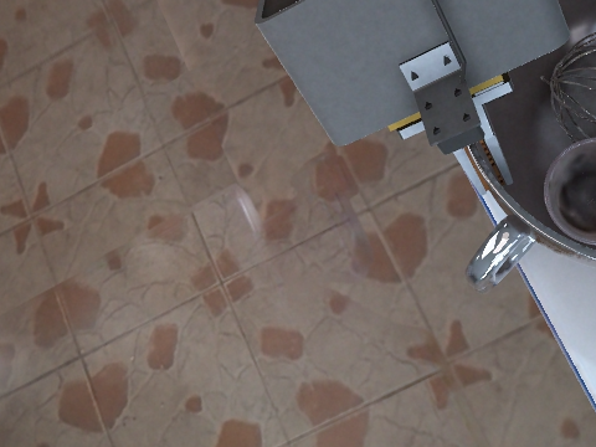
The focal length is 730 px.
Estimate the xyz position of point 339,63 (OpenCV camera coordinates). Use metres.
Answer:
(0.021, -0.081, 0.373)

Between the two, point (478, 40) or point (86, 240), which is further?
point (86, 240)

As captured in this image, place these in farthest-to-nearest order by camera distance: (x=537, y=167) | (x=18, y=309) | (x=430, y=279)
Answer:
(x=18, y=309), (x=430, y=279), (x=537, y=167)

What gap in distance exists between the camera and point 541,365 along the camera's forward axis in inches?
50.03

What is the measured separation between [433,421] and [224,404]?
0.401m

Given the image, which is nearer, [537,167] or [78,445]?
[537,167]

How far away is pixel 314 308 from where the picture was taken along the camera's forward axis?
1404mm

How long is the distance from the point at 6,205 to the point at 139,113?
359mm

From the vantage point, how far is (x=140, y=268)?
4.989ft

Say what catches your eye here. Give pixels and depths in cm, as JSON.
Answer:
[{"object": "small clear cup", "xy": [595, 194], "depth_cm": 52.2}]

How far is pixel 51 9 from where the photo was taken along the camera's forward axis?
171.3cm

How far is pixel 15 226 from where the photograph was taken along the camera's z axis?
5.323 feet

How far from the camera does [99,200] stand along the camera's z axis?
157.9 cm

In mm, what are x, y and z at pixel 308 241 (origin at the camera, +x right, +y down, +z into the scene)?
(21, 35, 1434)

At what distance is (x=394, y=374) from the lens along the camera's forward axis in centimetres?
133.8

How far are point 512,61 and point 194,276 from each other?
3.862ft

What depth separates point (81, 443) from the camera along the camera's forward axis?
148.0 centimetres

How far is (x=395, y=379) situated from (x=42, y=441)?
727 millimetres
